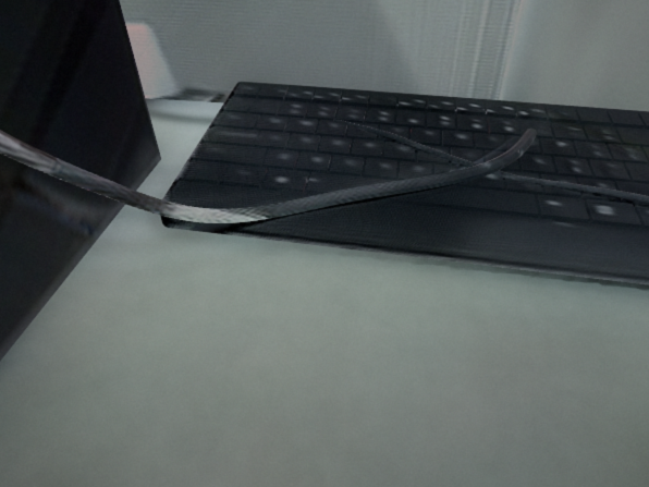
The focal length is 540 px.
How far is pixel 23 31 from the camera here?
214 mm

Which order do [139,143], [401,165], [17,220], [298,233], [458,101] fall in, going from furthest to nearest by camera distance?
1. [458,101]
2. [139,143]
3. [401,165]
4. [298,233]
5. [17,220]

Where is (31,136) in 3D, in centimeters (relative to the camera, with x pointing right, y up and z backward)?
(-12.3, 4.5, -22.4)

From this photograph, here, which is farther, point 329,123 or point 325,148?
point 329,123

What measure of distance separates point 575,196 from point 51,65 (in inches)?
9.81

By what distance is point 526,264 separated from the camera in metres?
0.244

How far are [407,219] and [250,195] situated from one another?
7.9cm

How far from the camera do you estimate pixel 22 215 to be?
0.224m

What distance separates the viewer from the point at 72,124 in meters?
0.249

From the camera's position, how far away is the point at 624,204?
25.5cm

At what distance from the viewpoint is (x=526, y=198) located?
260 mm

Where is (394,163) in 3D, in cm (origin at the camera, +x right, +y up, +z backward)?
(3.7, 4.2, -28.4)

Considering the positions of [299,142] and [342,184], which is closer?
[342,184]

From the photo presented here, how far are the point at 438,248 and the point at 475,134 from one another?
0.307 feet

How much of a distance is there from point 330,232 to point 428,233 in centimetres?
4.6

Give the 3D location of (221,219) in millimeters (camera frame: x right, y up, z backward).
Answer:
(-45, 10, -233)

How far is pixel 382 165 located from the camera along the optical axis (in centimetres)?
28.4

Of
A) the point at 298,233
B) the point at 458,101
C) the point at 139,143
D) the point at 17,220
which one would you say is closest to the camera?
the point at 17,220

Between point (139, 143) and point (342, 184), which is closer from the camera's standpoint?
point (342, 184)

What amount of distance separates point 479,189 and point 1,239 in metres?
0.214

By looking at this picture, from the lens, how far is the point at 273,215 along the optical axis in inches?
9.46

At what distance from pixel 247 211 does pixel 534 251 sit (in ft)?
0.422

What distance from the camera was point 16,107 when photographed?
21.5 cm
